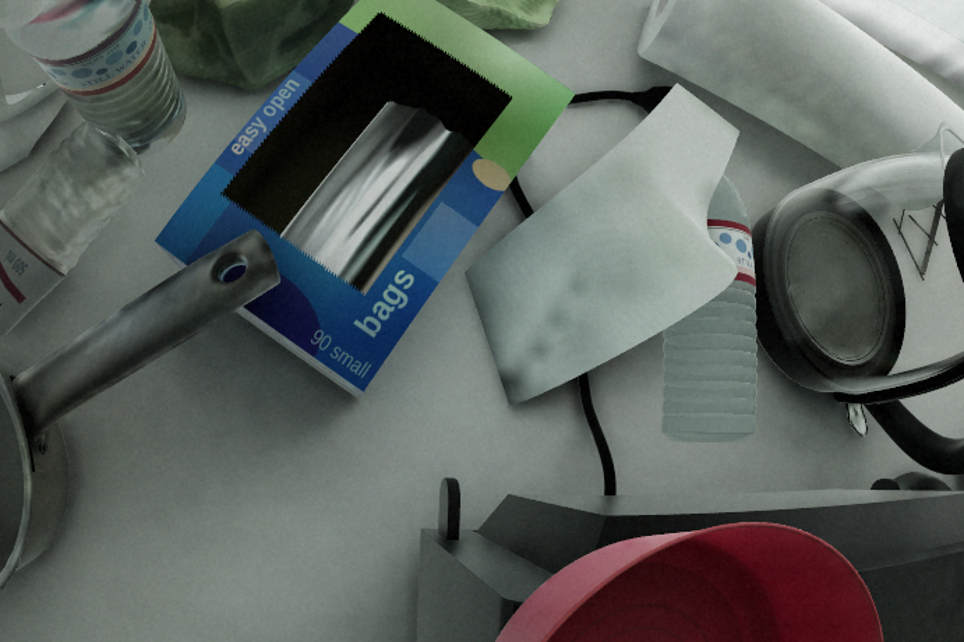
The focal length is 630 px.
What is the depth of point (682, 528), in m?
0.210
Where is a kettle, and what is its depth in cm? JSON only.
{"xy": [918, 258], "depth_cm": 27.7}
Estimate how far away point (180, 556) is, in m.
0.332
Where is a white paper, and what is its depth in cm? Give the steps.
Location: (600, 249)
Endpoints: (558, 192), (674, 323)
Size in the image = sqrt((674 - 558)^2 + (323 - 192)^2) = 175 px
Physical size: about 10.5 cm
Distance = focal length * physical size / size in the image = 630 * 10.5 / 175 = 37.8 cm
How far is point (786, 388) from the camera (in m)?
0.426
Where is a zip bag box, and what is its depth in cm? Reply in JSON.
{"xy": [364, 115], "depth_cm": 38.4}
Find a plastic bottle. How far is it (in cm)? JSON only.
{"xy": [726, 346], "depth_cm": 35.2}
